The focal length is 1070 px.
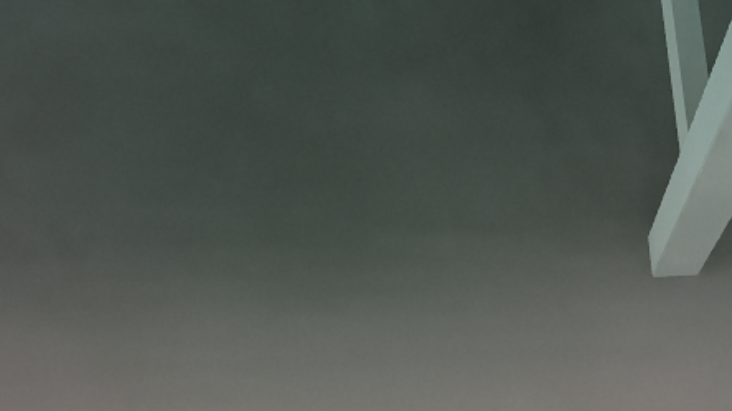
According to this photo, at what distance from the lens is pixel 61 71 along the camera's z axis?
113.1cm

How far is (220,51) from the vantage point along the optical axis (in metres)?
1.114

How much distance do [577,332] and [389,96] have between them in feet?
0.971

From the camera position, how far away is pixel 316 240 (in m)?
1.030

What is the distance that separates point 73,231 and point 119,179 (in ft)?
0.231

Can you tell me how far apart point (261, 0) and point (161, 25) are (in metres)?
0.110

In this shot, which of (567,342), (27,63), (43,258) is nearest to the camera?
(567,342)

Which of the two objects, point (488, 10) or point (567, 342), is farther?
point (488, 10)

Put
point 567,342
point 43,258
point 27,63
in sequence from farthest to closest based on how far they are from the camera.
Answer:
point 27,63 → point 43,258 → point 567,342

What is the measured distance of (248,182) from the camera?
41.72 inches

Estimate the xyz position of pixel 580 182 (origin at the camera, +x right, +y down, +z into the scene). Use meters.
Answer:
(0.200, -0.021, 1.017)

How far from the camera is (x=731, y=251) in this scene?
97.7 centimetres

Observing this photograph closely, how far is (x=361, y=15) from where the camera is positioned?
1107 mm

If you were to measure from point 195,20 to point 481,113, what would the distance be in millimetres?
319

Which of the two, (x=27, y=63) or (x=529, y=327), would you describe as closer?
(x=529, y=327)

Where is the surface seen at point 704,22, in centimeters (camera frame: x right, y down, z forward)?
(32.5, -17.6, 105.6)

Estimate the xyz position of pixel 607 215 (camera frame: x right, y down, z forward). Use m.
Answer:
(0.222, 0.009, 1.002)

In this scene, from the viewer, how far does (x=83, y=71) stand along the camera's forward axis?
112.8cm

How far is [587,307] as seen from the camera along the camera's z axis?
3.200 ft

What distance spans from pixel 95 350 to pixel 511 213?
41.8 centimetres

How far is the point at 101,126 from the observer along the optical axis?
1.102 metres

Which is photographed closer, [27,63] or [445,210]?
[445,210]

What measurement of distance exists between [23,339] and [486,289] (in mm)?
450
